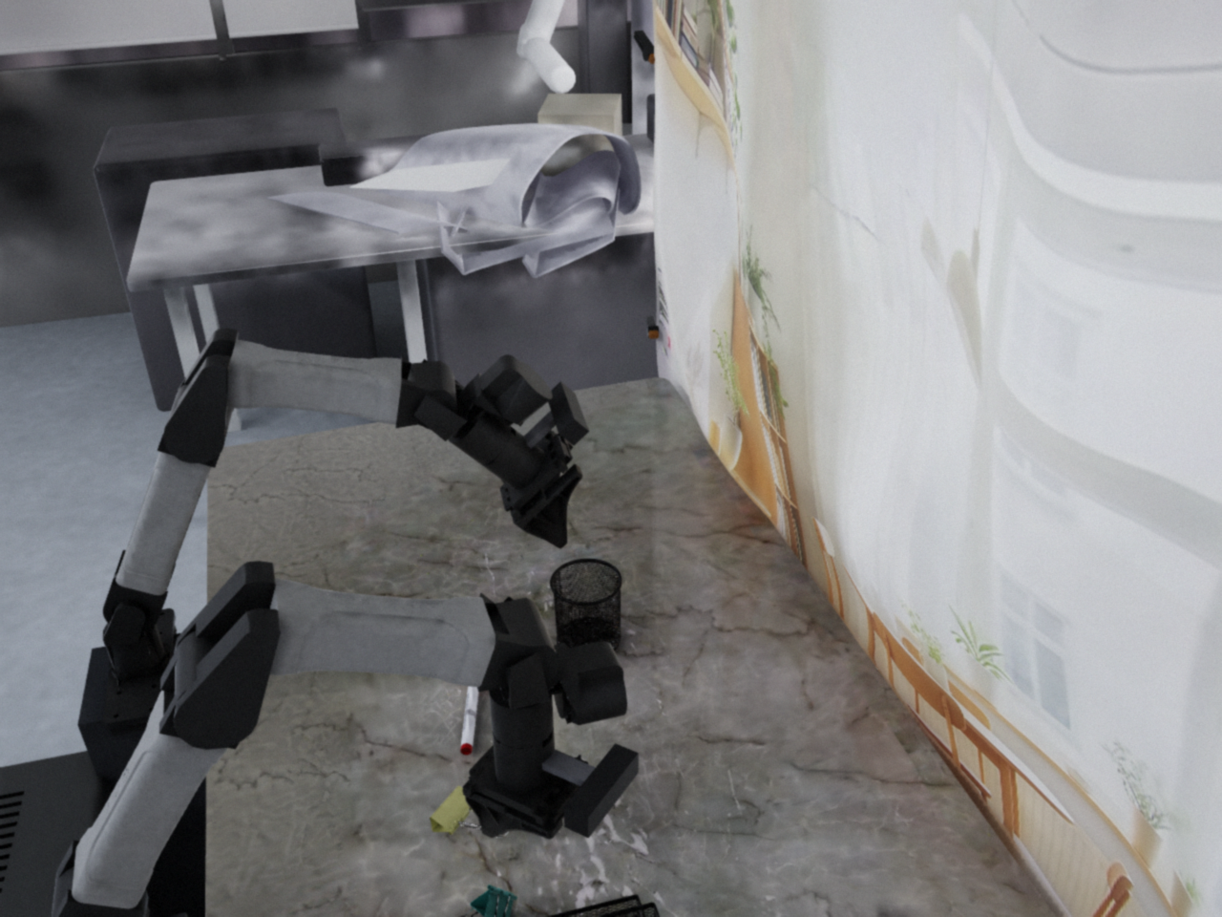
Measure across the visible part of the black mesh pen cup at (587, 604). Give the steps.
Real size ≈ 8.2 cm
Edge pixels: (554, 603), (620, 605)
Apparent size = √((620 - 554)² + (605 - 603)²) = 66 px
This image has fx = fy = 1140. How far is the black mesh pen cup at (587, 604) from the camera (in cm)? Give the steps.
Distance = focal length × real size / apparent size = 1140 × 8.2 / 66 = 141.6 cm
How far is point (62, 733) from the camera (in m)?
2.36
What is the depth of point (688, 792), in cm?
125.4
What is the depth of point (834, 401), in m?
1.30
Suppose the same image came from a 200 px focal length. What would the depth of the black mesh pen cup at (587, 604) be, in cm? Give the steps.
Distance = focal length × real size / apparent size = 200 × 8.2 / 66 = 24.8 cm
